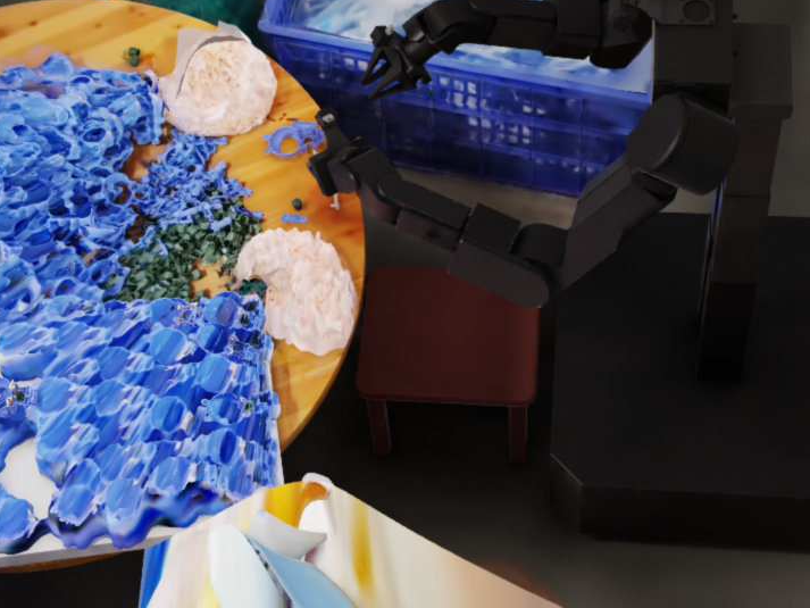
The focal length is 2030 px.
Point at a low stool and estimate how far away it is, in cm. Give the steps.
Pixel: (427, 344)
Edge pixels: (358, 358), (537, 369)
Apparent size = sqrt((537 - 358)^2 + (369 - 358)^2) = 179 px
True size: about 33.6 cm
Depth = focal length * true size / apparent size = 2030 * 33.6 / 179 = 381.1 cm
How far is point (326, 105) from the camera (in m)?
4.312
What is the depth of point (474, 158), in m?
4.310
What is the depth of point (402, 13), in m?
4.239
